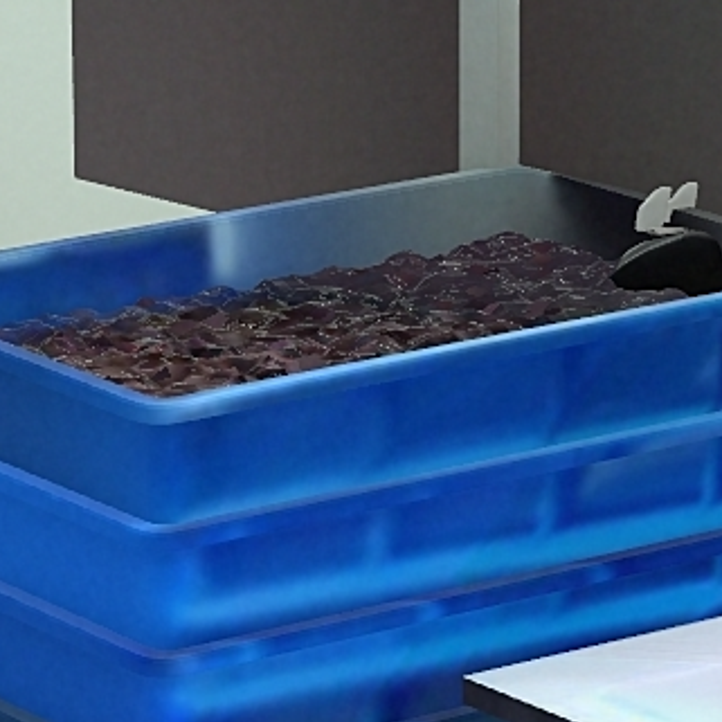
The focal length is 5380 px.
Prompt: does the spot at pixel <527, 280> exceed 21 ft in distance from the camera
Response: No.

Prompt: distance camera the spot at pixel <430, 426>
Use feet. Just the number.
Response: 11.4

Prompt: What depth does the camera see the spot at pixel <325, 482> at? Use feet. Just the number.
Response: 11.3

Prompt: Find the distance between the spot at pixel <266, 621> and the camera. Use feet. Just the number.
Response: 11.3

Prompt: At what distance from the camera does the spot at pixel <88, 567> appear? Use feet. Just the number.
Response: 11.3

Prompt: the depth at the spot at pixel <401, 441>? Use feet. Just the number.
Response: 11.4

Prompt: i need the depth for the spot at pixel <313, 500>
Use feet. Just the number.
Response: 11.2

